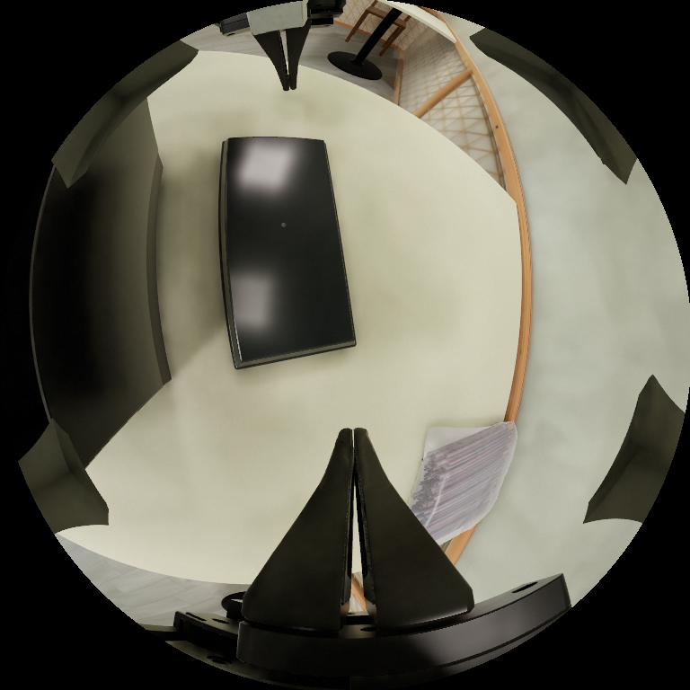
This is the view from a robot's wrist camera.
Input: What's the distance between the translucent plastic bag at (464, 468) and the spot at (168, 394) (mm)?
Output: 359
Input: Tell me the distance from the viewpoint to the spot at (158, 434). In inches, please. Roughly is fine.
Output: 7
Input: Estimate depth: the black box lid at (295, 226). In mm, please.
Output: 185
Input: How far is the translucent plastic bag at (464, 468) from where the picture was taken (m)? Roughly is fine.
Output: 0.27
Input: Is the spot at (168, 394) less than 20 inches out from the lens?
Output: Yes
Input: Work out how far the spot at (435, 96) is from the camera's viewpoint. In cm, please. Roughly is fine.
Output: 69
